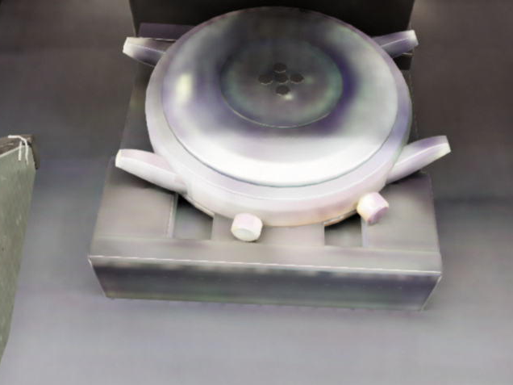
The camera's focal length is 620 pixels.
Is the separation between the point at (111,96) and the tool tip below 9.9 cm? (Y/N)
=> Y
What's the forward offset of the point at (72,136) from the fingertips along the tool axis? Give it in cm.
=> The remaining forward travel before the fingers are even with the point at (72,136) is 3 cm.
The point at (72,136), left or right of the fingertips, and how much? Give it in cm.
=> Lining my fingers up with the point at (72,136) takes a sideways move of 4 cm left.
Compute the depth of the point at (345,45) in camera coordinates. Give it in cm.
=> The picture puts the point at (345,45) at a depth of 12 cm.
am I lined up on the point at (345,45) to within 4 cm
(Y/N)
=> Y
